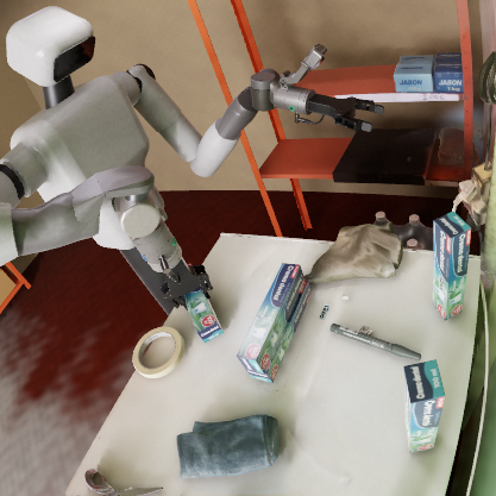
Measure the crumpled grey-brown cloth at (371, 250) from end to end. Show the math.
Physical span ≈ 14.4 cm
Edge pixels: (322, 254), (403, 248)
Span in the image = √((403 − 322)² + (254 − 248)²) = 81 px
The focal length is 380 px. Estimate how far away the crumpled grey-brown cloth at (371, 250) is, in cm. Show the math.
Depth = focal length × physical span ÷ span in the image = 380 × 14.4 ÷ 81 = 67.6 cm
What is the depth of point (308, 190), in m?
2.477
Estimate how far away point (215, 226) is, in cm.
249.5
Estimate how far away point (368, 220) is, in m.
2.127
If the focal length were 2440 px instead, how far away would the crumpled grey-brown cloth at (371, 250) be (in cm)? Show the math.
Depth = focal length × physical span ÷ span in the image = 2440 × 14.4 ÷ 81 = 433.8 cm
